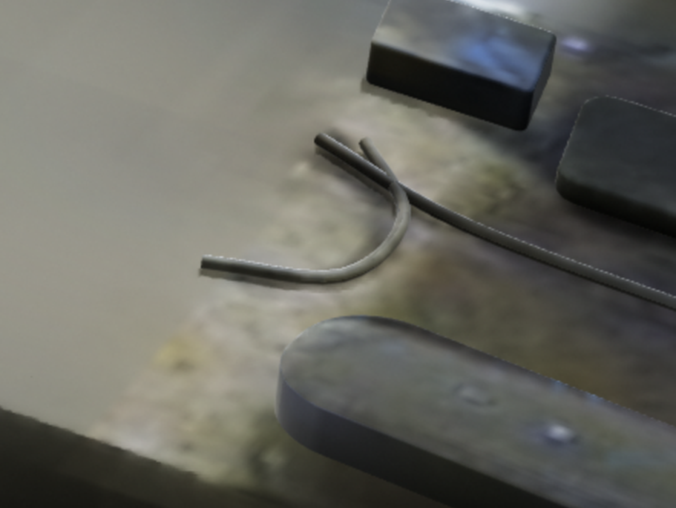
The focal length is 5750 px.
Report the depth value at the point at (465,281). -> roughly 221 centimeters
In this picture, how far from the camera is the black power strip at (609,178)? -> roughly 227 centimeters
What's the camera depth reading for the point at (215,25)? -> roughly 236 centimeters
